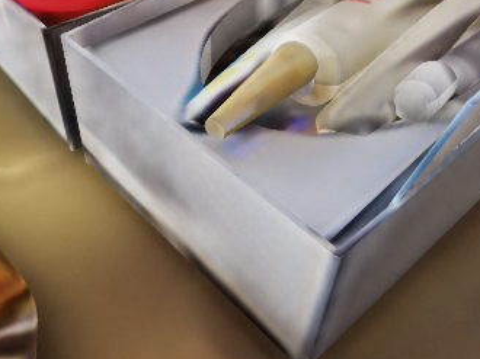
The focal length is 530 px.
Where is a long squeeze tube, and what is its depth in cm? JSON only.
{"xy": [316, 42], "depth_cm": 16.9}
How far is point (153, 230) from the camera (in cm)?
20.1
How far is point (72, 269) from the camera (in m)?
0.19
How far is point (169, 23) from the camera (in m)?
0.20
